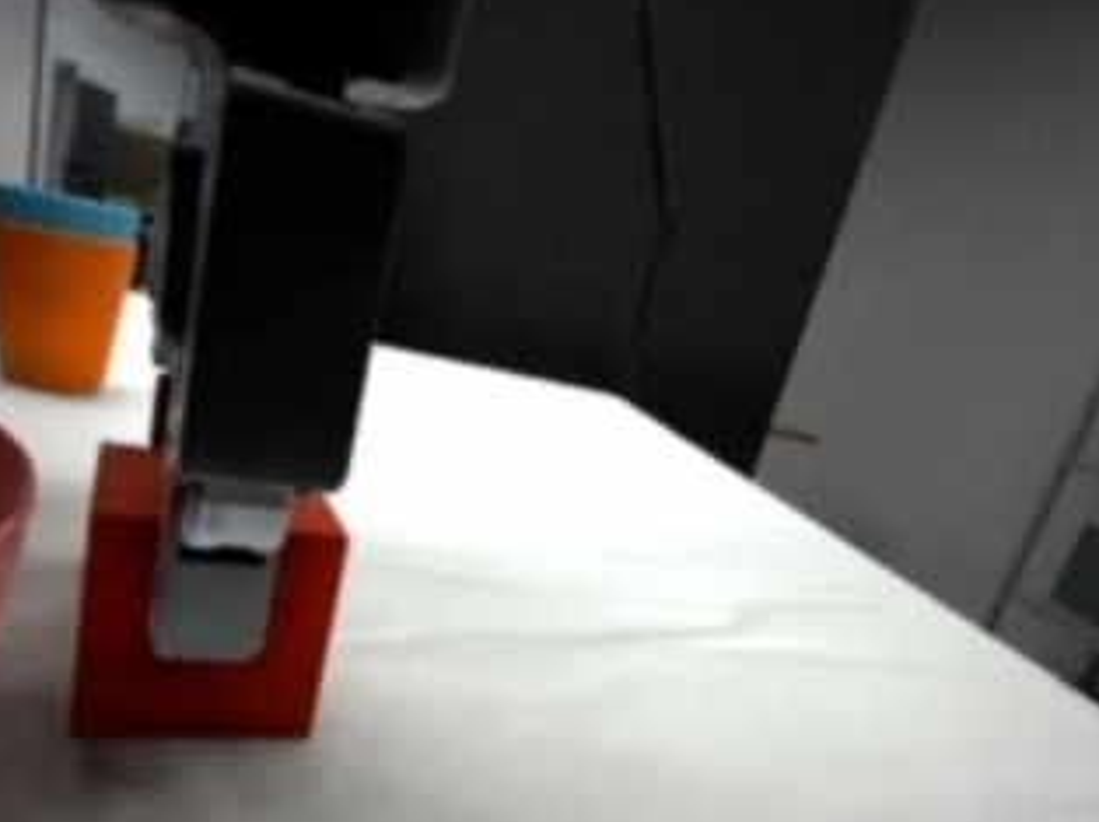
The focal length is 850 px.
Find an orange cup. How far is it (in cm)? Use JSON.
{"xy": [33, 271], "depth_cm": 42.6}
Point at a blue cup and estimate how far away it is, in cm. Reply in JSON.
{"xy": [124, 232], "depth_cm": 44.6}
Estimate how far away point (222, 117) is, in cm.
11.7
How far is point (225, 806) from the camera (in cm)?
17.6
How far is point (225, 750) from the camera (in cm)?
19.4
